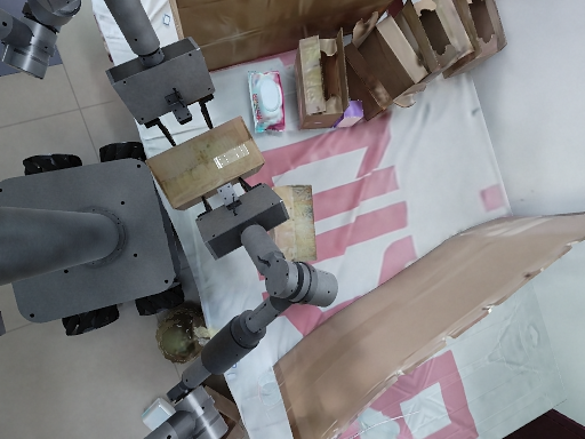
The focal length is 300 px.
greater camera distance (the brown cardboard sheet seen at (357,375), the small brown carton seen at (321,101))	the small brown carton
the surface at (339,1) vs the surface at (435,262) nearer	the surface at (339,1)
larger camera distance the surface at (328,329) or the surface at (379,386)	the surface at (328,329)
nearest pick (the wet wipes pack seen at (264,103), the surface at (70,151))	the wet wipes pack seen at (264,103)
